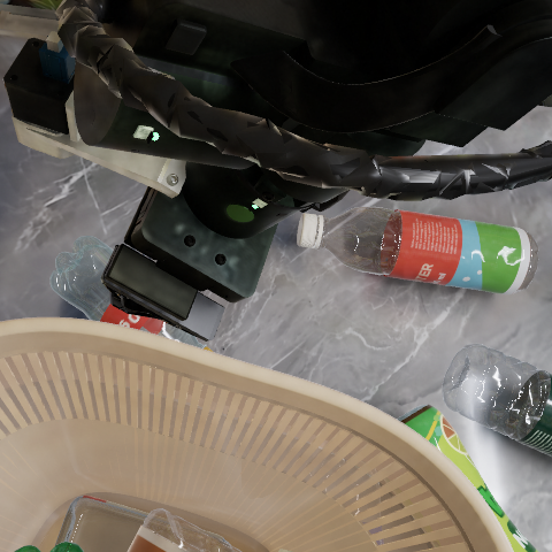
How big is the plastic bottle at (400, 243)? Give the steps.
Real span ≈ 18.7 cm
Endpoints: (322, 232), (538, 265)
Span in pixels = sqrt((538 - 322)^2 + (265 - 232)^2) = 219 px
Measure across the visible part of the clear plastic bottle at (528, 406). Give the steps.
Real span ≈ 6.1 cm
Endpoints: (513, 440), (545, 371)
Span in pixels = sqrt((545 - 513)^2 + (440 - 371)^2) = 76 px
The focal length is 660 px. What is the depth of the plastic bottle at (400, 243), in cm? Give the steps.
Distance from the camera = focal length * real span / span in pixels = 660 * 18.7 / 219 = 56.4 cm
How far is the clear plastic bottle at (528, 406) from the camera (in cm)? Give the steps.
Distance from the camera = focal length * real span / span in pixels = 660 * 6.1 / 76 = 53.0 cm
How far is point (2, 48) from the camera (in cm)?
67.5
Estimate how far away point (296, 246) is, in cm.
61.1
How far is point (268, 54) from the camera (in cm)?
20.3
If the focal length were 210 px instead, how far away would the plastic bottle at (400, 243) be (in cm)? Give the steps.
Distance from the camera = focal length * real span / span in pixels = 210 * 18.7 / 219 = 17.9 cm
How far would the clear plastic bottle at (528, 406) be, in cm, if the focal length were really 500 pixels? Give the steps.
Distance from the camera = focal length * real span / span in pixels = 500 * 6.1 / 76 = 40.1 cm
